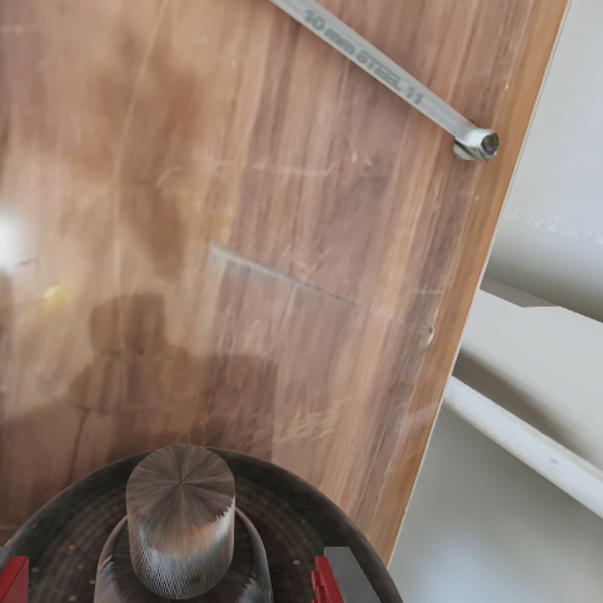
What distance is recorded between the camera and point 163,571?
11.8 cm

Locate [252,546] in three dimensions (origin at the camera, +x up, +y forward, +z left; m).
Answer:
(-0.064, 0.141, 0.019)

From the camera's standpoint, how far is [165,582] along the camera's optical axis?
11.9 cm

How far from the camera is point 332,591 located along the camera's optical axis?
0.302ft

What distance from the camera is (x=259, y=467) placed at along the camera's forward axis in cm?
19.4

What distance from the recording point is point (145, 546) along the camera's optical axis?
0.12m

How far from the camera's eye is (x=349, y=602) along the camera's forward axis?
0.09m

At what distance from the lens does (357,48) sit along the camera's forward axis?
6.41 inches

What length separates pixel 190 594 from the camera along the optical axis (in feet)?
0.40

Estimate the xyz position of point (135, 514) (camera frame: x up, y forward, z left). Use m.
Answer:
(-0.049, 0.115, 0.044)

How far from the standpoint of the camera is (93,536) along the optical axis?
0.15 meters
